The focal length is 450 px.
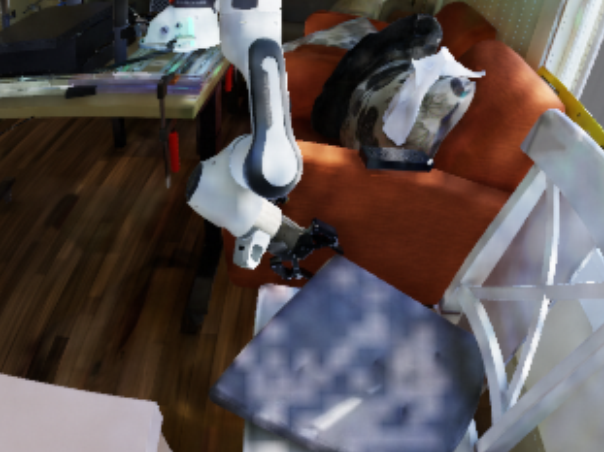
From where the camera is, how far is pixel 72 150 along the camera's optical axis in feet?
7.454

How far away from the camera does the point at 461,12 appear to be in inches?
65.90

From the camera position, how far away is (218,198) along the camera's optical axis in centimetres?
76.5

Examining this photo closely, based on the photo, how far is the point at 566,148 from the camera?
606mm

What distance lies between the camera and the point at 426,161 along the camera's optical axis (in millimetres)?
928

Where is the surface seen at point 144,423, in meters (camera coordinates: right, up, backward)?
(-0.164, -0.185, -0.399)

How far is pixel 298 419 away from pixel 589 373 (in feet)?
1.439

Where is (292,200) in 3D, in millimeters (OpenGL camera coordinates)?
(-22, 54, -980)

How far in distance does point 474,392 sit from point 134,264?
131.1 centimetres

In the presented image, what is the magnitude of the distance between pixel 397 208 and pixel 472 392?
0.430m

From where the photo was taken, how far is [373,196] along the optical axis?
0.951 meters

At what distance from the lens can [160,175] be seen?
6.837 ft

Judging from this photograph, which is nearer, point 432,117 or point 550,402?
point 550,402

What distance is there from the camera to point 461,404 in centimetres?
68.2

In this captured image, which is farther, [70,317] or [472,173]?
[70,317]

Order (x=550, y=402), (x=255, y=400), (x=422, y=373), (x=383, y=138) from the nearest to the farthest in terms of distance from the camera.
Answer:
(x=550, y=402) < (x=255, y=400) < (x=422, y=373) < (x=383, y=138)

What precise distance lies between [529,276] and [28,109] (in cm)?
122.4

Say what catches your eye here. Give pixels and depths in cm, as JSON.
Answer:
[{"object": "seat cushion", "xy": [364, 365], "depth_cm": 75.3}, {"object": "white cloth", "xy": [404, 115], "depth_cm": 102.7}, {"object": "dark blanket", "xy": [383, 49], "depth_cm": 116.4}]
